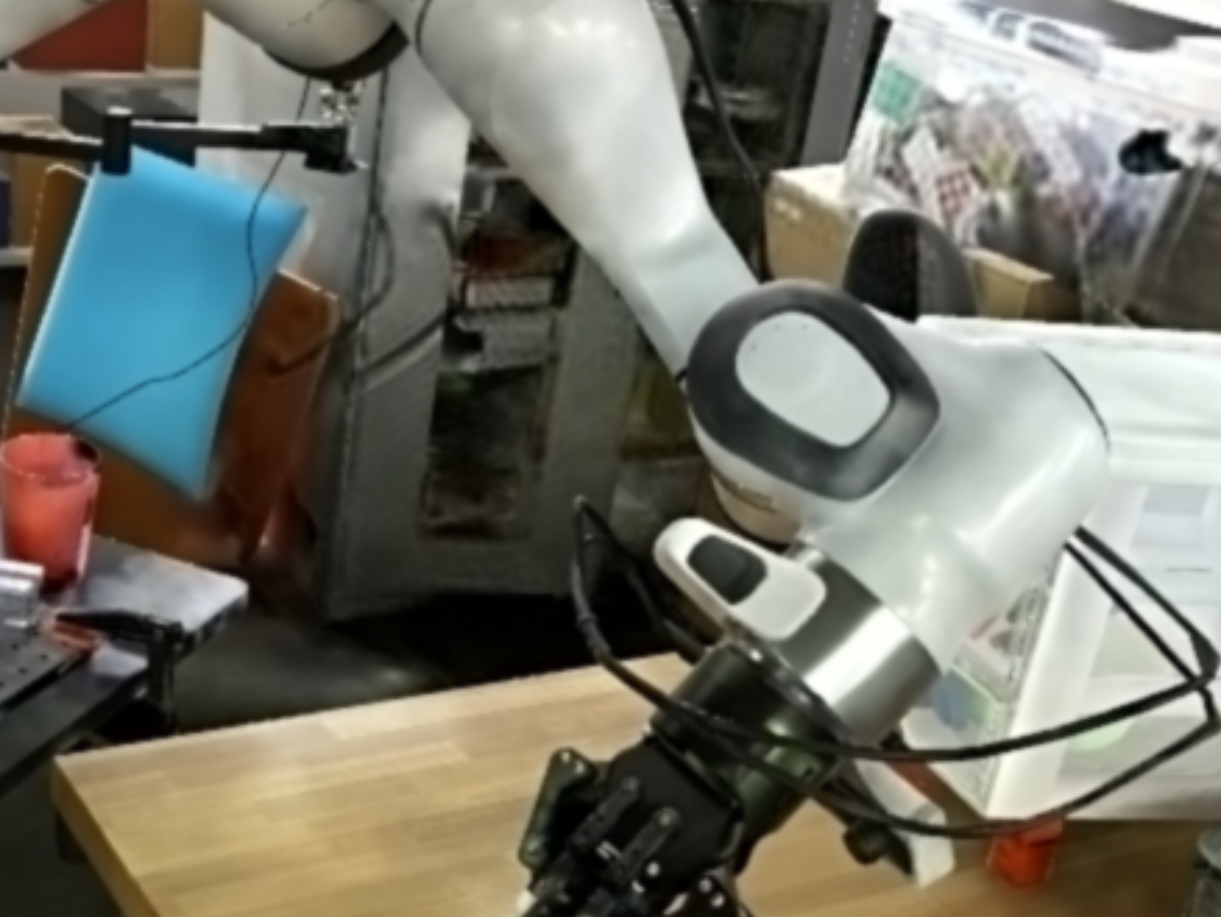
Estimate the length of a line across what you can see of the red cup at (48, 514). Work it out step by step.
Actual span ≈ 6.8 cm
Endpoints: (0, 514), (91, 514)
Span in the image = 91 − 0 = 91 px
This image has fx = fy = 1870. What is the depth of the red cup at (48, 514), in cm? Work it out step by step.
Distance = focal length × actual span / span in the image = 1870 × 6.8 / 91 = 139.7 cm
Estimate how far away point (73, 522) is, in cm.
142.7
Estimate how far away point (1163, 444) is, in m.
1.132
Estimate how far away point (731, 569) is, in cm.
79.2
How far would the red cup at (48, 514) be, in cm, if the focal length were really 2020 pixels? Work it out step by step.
Distance = focal length × actual span / span in the image = 2020 × 6.8 / 91 = 150.9 cm
